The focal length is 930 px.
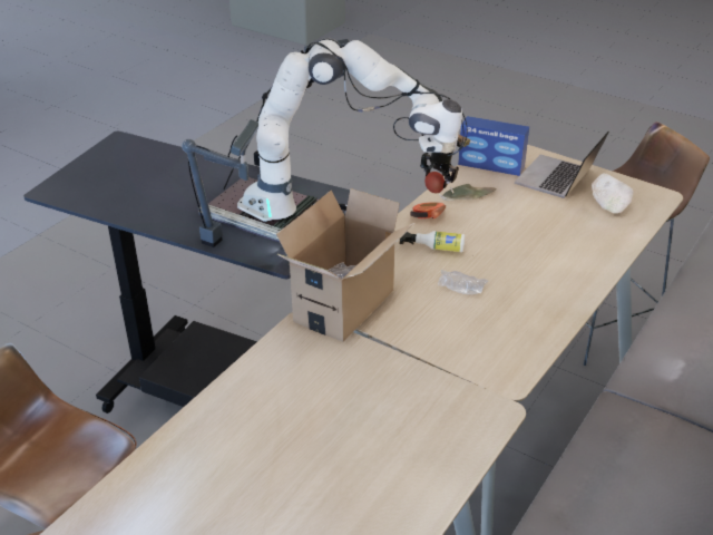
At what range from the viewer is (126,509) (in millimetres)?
2581

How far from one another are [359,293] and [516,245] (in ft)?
2.590

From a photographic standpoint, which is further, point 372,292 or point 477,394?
point 372,292

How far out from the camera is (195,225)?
137.68 inches

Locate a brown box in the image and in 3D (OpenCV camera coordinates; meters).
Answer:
[361,227], at (0.018, -0.140, 3.295)

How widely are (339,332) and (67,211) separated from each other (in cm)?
123.3

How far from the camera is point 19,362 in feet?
10.481

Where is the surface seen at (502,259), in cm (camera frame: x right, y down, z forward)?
(55.8, -3.2, 353.5)

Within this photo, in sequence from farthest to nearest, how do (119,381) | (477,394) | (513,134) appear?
(119,381) > (513,134) > (477,394)

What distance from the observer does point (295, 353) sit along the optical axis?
3104 mm

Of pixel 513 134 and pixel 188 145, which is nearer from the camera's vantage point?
pixel 188 145

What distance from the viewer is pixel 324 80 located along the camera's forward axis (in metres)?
3.057

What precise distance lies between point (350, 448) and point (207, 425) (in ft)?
1.468

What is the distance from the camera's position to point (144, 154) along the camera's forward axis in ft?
12.888

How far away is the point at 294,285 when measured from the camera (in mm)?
3135

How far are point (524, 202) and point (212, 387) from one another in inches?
62.86

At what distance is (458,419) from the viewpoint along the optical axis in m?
2.859

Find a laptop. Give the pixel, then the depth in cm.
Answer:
(548, 174), 400.8 cm

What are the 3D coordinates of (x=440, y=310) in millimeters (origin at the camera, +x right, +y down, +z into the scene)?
(298, 152, 3288)
